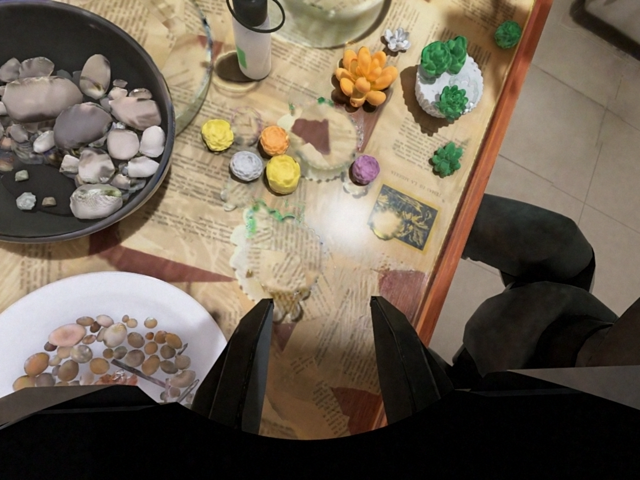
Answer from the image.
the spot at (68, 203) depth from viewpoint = 190mm
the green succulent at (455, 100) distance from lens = 239mm
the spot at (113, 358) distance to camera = 207mm
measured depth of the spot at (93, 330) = 202mm
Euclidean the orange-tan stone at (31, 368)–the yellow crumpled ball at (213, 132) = 214mm
